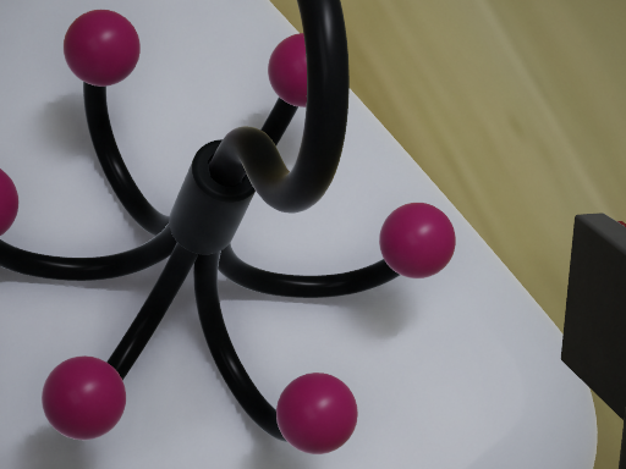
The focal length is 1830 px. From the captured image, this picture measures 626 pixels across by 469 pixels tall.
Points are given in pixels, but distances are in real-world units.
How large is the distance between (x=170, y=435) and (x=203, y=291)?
0.037 meters

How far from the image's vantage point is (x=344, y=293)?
1.594 ft

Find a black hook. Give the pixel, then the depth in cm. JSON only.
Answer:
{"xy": [324, 415], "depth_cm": 42.7}

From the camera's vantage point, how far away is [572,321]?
0.268 m

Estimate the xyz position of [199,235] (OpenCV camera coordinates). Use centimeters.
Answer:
(-2.7, 0.0, 44.0)

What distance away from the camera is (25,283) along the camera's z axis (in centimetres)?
47.1

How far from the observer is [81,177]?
489 mm

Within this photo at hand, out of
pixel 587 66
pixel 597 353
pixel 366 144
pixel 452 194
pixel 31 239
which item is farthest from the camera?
pixel 587 66

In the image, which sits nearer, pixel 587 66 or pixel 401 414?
pixel 401 414

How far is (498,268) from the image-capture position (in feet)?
1.695

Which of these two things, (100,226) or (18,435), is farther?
(100,226)

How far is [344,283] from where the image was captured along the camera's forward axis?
0.484m

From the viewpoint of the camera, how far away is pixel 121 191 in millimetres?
484

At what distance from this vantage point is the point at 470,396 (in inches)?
19.27

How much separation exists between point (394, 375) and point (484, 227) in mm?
136

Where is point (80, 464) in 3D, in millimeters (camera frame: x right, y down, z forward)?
(-58, 57, 453)

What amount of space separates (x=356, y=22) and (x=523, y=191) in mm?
83

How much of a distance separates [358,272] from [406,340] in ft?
0.079
